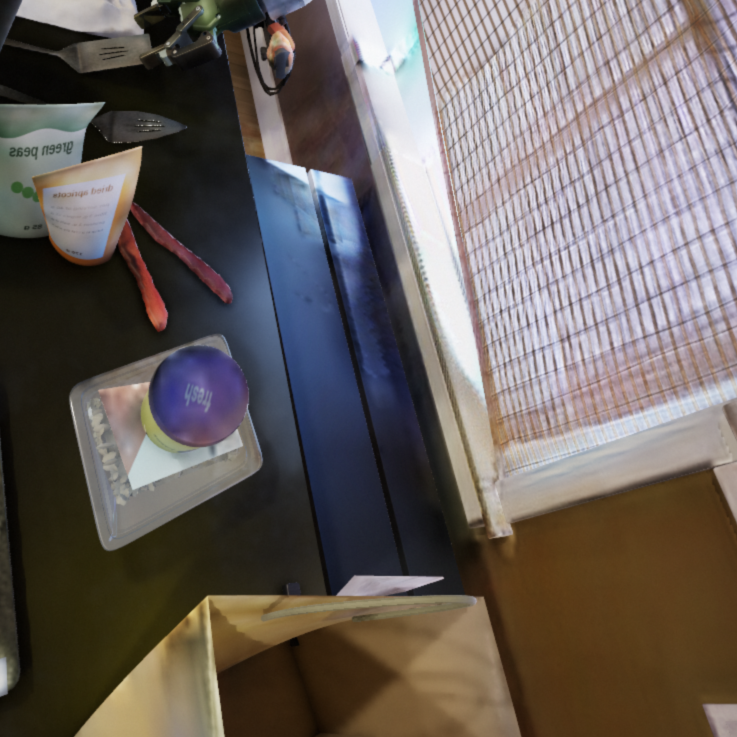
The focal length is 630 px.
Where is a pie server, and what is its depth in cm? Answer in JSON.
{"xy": [115, 125], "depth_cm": 81.8}
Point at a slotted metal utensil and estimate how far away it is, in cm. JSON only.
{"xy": [83, 60], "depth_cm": 83.7}
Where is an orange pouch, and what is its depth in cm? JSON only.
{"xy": [92, 208], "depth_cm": 61.0}
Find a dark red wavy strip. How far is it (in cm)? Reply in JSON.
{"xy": [217, 284], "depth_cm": 78.4}
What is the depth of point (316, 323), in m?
1.267
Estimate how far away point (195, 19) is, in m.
0.799
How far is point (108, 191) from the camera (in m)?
0.604
